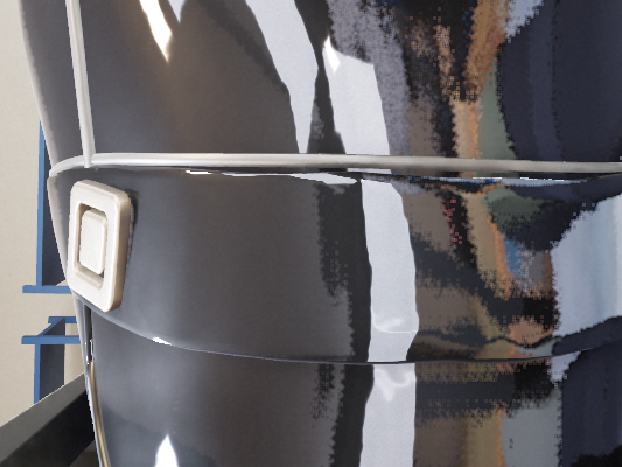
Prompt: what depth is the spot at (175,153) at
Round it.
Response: About 0.06 m.

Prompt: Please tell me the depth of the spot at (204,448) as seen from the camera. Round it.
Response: About 0.06 m.

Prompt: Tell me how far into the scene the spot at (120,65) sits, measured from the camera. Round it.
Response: About 0.06 m.

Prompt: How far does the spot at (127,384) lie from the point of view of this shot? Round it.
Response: About 0.06 m.

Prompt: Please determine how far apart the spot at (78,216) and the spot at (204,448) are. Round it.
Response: About 0.03 m.

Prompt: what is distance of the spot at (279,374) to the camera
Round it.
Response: About 0.05 m.

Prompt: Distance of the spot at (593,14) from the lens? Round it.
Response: About 0.06 m.

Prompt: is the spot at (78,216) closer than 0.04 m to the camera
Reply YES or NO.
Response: NO.

